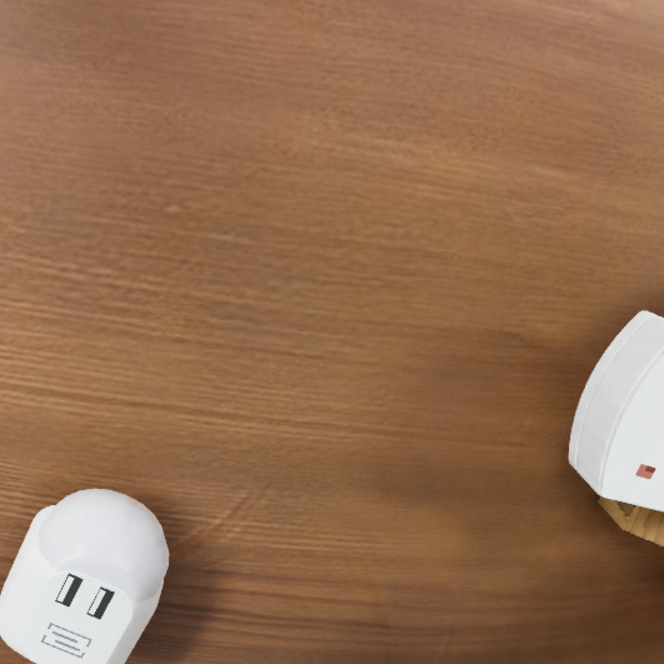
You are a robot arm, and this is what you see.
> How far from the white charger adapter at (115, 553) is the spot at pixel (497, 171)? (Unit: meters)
0.179 m
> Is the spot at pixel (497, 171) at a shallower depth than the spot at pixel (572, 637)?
yep
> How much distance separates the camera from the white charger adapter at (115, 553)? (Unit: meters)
0.236 m
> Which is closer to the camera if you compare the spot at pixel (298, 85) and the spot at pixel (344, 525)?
the spot at pixel (298, 85)
